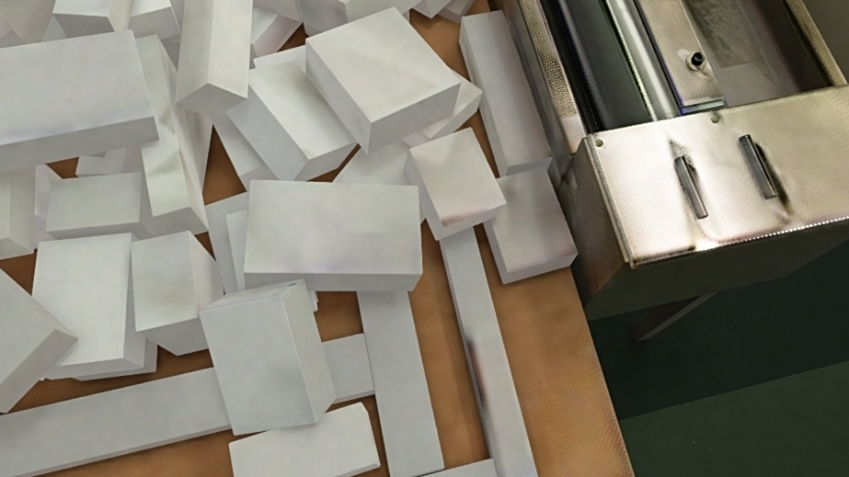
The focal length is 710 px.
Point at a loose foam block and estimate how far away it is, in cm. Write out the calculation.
Location: (97, 104)
Edges: (51, 40), (75, 156)
Apparent span = √((75 - 51)² + (156 - 40)²) = 118 px
Actual span ≈ 10.1 cm
Depth = focal length × actual span / apparent span = 710 × 10.1 / 118 = 60.8 cm
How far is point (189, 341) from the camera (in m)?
0.666
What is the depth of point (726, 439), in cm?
131.2
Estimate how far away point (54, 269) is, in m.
0.634
